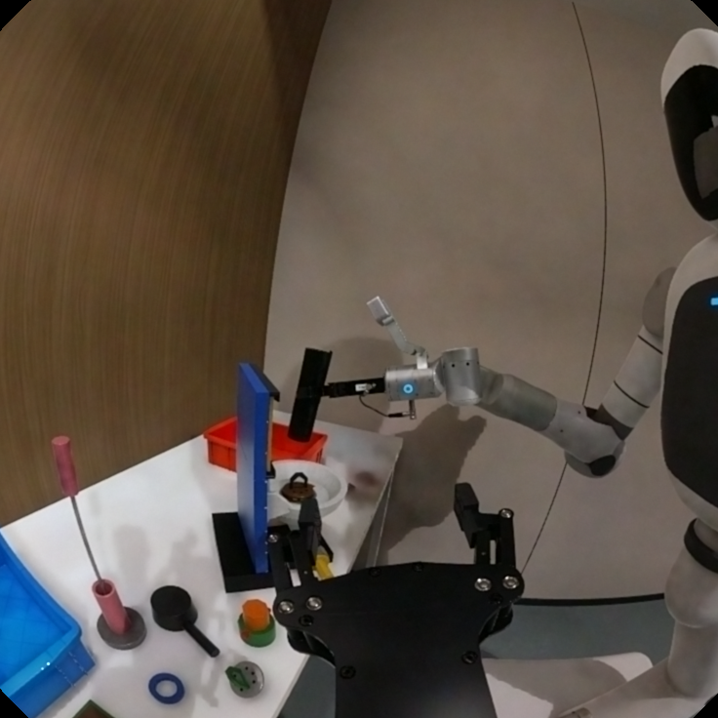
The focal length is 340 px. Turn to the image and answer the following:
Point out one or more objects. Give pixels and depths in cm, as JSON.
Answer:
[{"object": "ring", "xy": [173, 679], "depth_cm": 19.0}, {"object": "holder", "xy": [117, 634], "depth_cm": 21.2}, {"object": "green cylinder", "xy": [253, 639], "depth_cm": 26.6}, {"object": "pan", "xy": [178, 611], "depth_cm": 26.8}, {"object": "rod", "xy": [72, 488], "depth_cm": 19.5}]

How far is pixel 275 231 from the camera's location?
3.402 feet

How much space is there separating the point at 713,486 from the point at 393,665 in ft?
1.15

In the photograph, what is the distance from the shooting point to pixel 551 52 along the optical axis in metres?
0.72

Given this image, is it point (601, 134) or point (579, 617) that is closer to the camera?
point (601, 134)

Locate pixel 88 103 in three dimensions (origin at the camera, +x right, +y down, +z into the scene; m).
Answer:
(-0.454, -0.427, 0.313)

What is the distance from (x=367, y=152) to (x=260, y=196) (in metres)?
0.37

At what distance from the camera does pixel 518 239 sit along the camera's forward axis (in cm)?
87.2

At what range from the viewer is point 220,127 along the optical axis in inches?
25.72

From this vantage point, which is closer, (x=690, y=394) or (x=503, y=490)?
(x=690, y=394)

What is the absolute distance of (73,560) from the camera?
11.57 inches

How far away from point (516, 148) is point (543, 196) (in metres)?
0.18

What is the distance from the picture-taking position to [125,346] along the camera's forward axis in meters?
0.55

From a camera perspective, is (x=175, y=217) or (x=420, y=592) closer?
(x=420, y=592)

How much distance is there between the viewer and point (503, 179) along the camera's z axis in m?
0.86

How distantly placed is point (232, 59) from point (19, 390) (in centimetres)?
89.0

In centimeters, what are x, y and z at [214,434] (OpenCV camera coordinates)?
(-32.8, 17.1, 70.1)

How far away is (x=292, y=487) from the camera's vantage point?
1.442 ft
